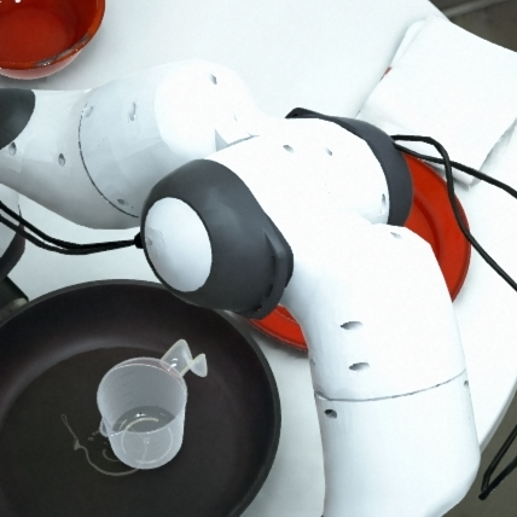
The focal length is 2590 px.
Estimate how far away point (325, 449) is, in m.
1.826
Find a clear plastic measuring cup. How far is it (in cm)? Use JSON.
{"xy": [161, 429], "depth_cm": 237.1}
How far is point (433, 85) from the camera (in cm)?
270.0
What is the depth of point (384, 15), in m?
2.783
